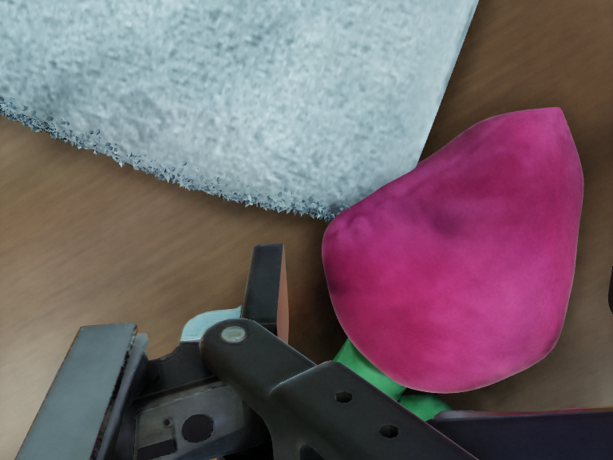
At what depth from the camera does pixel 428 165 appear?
0.150 metres

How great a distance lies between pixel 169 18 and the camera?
5.69 inches

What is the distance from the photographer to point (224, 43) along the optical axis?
0.146 metres

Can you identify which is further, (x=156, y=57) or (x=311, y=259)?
(x=311, y=259)

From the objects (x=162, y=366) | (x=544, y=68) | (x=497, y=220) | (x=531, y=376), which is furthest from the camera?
(x=531, y=376)

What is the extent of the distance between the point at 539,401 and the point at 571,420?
0.358 feet

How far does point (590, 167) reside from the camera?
0.176 meters

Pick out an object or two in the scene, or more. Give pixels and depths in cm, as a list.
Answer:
- pink plush radish (482, 313): 14.0 cm

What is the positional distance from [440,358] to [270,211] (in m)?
0.061

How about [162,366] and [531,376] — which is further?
[531,376]

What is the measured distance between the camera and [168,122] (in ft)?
0.495

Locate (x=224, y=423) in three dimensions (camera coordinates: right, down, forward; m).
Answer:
(-0.014, 0.034, 0.113)

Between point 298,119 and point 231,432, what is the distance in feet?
0.232

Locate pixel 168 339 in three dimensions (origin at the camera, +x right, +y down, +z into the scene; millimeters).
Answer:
(-40, 32, 188)

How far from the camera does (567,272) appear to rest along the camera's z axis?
150 mm

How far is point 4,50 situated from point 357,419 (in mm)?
113

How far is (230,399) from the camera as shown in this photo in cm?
11.1

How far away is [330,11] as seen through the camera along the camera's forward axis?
14.4 cm
